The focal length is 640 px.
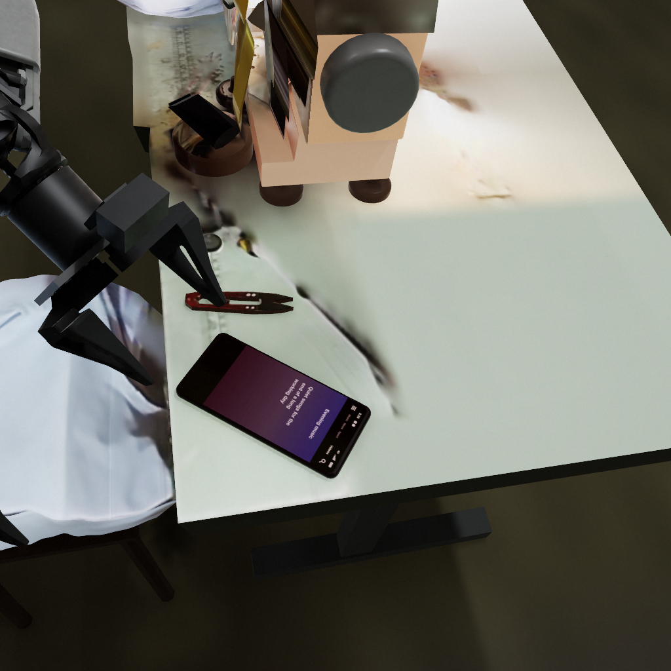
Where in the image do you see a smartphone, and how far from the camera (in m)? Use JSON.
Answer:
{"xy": [311, 424], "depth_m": 0.550}

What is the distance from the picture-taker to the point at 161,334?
793 mm

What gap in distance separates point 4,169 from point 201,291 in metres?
0.174

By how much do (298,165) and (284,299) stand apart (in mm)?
144

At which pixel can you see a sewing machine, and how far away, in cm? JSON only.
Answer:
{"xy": [356, 91], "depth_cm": 53.7}

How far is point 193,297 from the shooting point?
0.612 m

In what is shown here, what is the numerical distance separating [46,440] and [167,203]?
1.244 ft

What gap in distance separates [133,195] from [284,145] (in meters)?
0.292

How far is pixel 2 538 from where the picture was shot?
39.8 cm

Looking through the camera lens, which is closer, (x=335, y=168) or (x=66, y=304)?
(x=66, y=304)

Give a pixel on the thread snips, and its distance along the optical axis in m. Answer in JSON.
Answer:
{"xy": [271, 303], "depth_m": 0.618}

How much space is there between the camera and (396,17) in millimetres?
521

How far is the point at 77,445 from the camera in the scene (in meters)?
0.685

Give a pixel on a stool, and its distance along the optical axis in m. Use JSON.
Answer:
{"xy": [128, 540], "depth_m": 0.819}

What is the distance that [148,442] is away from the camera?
718 mm

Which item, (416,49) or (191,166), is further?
(191,166)

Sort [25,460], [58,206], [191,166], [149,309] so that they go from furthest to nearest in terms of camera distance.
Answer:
[149,309]
[191,166]
[25,460]
[58,206]

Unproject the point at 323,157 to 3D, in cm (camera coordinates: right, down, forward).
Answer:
(-1.2, -18.2, 65.4)

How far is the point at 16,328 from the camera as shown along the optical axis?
72.4 centimetres

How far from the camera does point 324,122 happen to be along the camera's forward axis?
59.5 cm

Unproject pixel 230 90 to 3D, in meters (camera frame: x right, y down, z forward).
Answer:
(-0.127, -0.297, 0.774)
